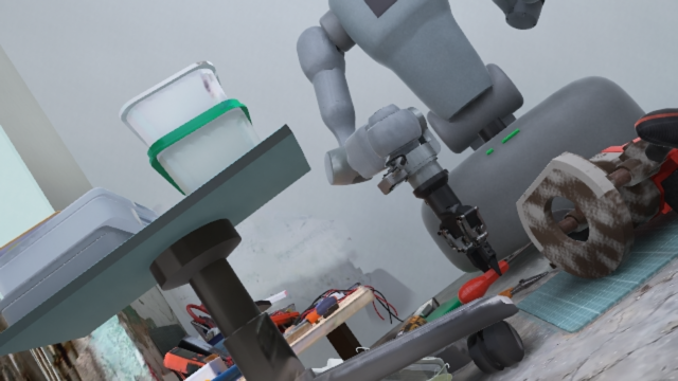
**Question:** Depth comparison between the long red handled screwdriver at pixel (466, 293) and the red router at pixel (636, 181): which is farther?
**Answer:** long red handled screwdriver

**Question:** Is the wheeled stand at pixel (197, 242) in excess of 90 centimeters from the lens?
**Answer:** No.

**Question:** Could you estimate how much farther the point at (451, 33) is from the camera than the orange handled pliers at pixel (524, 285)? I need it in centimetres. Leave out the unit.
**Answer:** 29.6

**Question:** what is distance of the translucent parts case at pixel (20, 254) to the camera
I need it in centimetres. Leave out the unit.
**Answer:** 60.7

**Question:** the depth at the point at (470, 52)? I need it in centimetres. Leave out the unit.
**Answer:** 124.0

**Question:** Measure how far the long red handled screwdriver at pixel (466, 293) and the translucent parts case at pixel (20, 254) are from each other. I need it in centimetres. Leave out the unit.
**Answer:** 62.7

